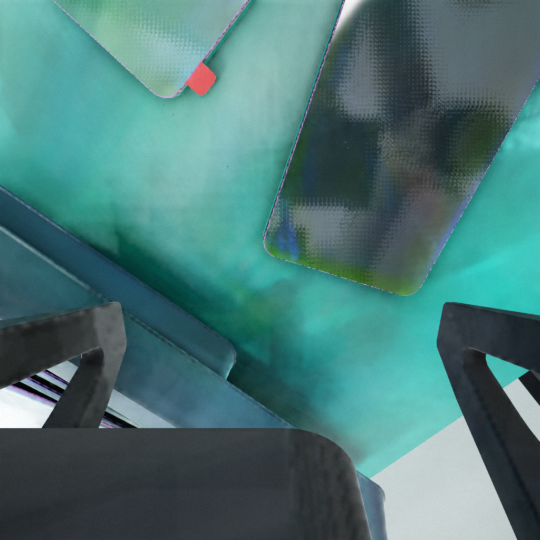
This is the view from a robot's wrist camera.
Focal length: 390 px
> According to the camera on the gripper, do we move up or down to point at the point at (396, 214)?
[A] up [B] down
A
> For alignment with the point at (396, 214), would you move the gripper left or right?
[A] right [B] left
A
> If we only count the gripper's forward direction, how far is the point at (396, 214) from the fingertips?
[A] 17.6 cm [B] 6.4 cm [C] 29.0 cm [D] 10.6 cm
B
